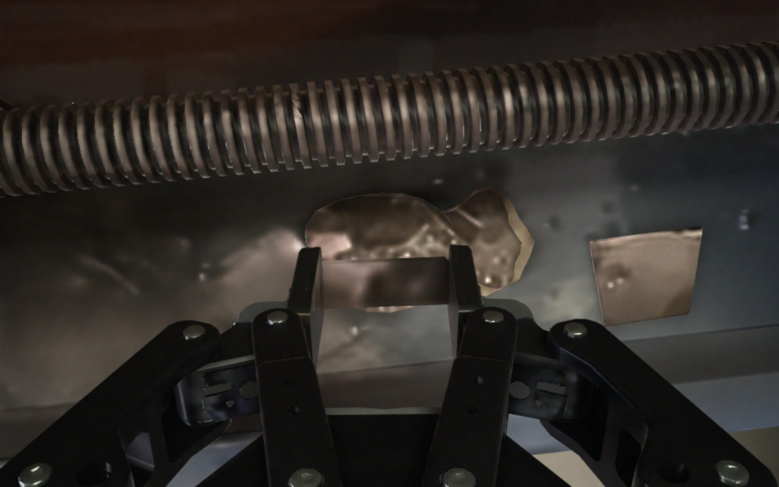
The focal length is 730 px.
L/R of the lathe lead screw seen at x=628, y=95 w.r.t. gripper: Right.
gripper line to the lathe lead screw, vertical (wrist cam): 4 centimetres up.
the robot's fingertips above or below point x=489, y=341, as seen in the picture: Above.
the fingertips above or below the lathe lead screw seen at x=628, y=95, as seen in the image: Below.
